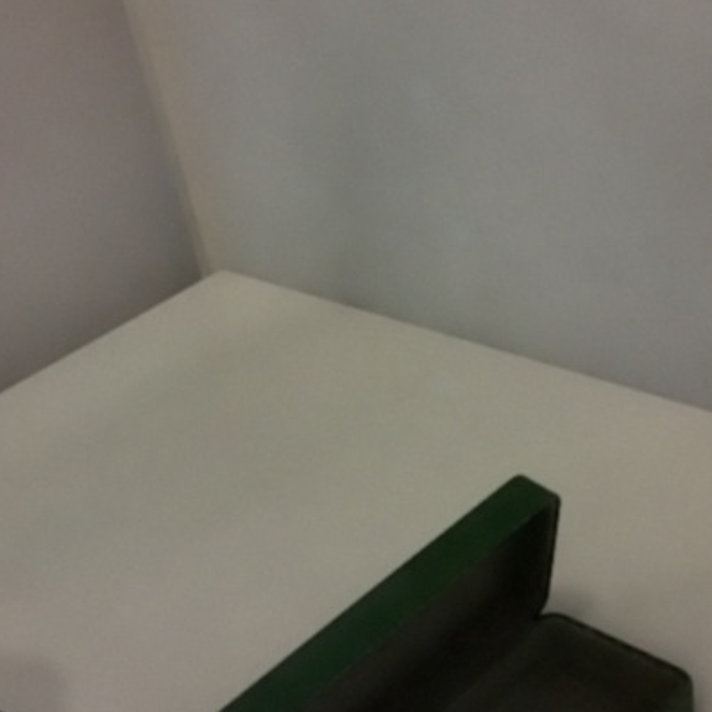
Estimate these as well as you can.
Is the surface at (555,510) or is the surface at (52,403) the farther one from the camera?
Answer: The surface at (52,403)
Is distance camera to the surface at (297,113) smaller than 20in?
Answer: No
How far away from the viewer does the surface at (621,374) sit? In inches, please.
Answer: 24.1in
Depth to the surface at (539,684), please. In inches, please.
Answer: 17.4in
Estimate the camera's range to the surface at (677,655). In inches, please.
Answer: 17.5in
What's the z-distance of the surface at (428,22) from the camera? In inches, please.
Answer: 23.4in
If I drew a straight line from the surface at (621,374) to the surface at (555,510), how long would it be? In inches, please.
Answer: 8.1in
